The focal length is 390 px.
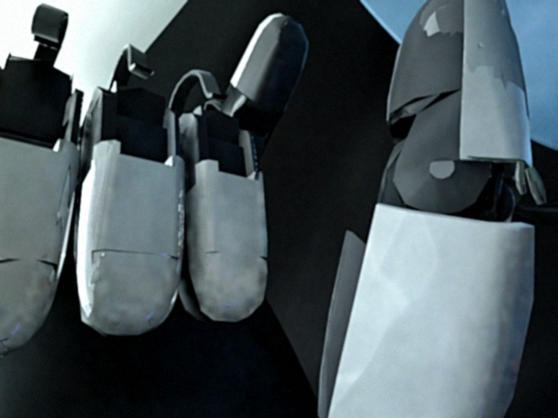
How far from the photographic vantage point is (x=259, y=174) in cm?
8.7

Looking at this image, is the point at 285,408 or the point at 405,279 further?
the point at 285,408

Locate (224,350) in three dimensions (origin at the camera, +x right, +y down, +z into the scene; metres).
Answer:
(-0.014, 0.036, 0.098)

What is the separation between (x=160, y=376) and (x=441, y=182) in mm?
70

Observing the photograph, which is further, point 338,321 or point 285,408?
point 285,408

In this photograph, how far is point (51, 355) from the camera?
77mm

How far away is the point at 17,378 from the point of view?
0.234ft

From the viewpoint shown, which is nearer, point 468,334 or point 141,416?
point 468,334

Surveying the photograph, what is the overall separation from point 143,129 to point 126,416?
56 mm

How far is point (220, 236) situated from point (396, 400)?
0.041 m

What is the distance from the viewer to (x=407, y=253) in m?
0.062

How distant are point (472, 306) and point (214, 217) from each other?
0.047 m

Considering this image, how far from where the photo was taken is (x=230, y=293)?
0.238ft

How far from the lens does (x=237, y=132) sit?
99mm

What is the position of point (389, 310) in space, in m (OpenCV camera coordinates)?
(0.017, 0.016, 0.061)

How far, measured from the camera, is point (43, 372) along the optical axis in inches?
2.91

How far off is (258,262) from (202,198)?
17 millimetres

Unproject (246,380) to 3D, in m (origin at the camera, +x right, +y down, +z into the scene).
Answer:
(-0.008, 0.041, 0.094)

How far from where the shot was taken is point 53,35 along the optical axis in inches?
2.78

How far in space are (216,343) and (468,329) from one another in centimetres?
6.3

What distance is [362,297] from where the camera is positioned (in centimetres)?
6.5
